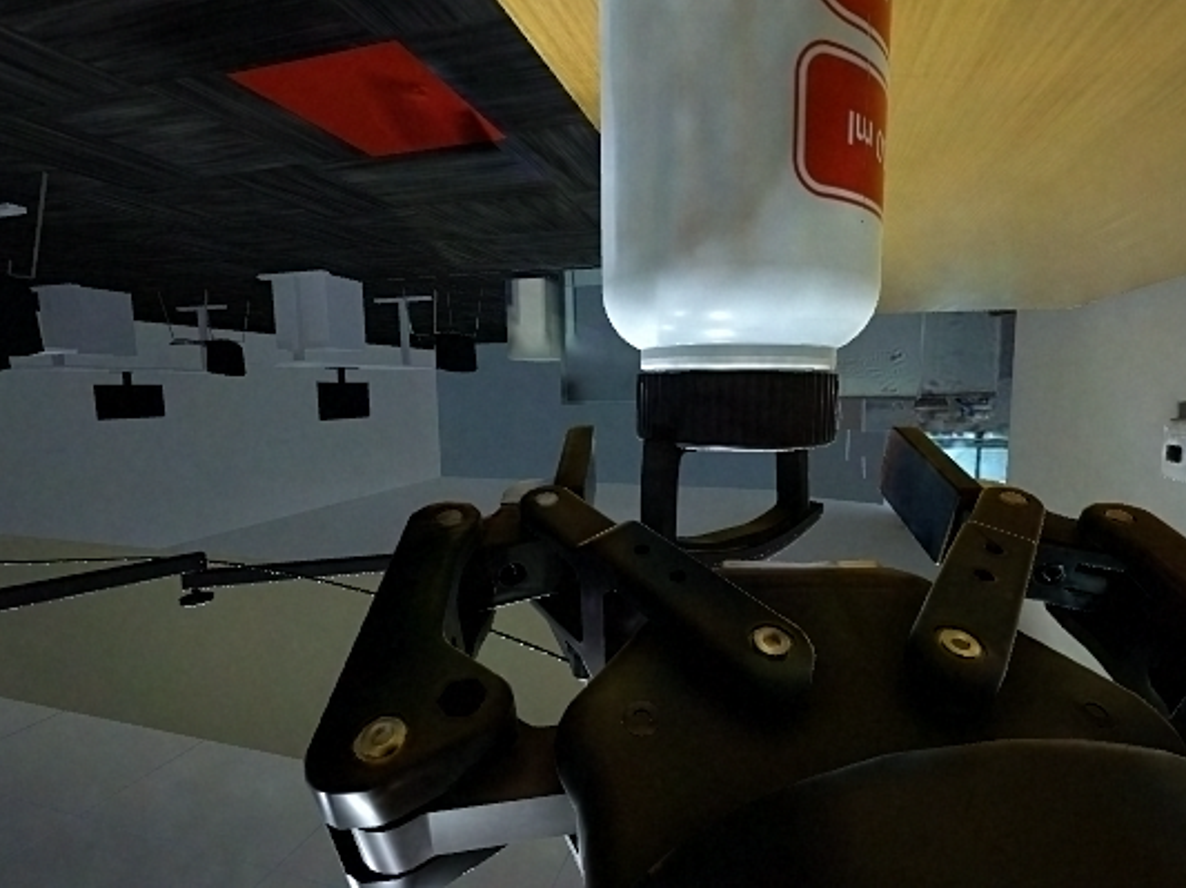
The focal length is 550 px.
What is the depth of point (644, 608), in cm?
8.6
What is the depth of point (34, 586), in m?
0.618
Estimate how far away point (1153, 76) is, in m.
0.389
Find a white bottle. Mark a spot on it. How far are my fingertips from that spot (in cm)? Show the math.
Where the fingertips would meet: pixel (733, 435), depth: about 17.3 cm
White bottle: pixel (706, 196), depth: about 14.0 cm
Ahead = object depth - fingertip depth = 14.0 - 17.3 = -3.3 cm
Right of the fingertips: about -1.2 cm
Down from the fingertips: about -6.1 cm
Distance = sqrt(ahead^2 + right^2 + down^2) = sqrt((-3.3)^2 + (-1.2)^2 + (-6.1)^2) = 7.0 cm
